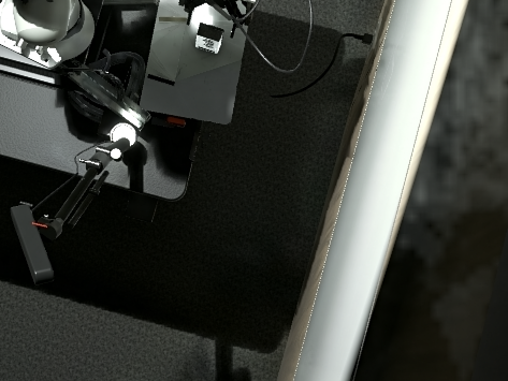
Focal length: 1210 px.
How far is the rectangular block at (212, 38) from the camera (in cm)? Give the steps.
Real span ≈ 5.5 cm
Opposite edges: (196, 34), (222, 41)
Span in pixels = sqrt((222 - 196)^2 + (41 - 34)^2) = 27 px
Depth = focal length * real span / span in pixels = 1210 * 5.5 / 27 = 246.5 cm
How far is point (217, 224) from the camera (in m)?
3.518
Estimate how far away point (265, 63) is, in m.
3.606
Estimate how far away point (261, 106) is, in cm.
358.1
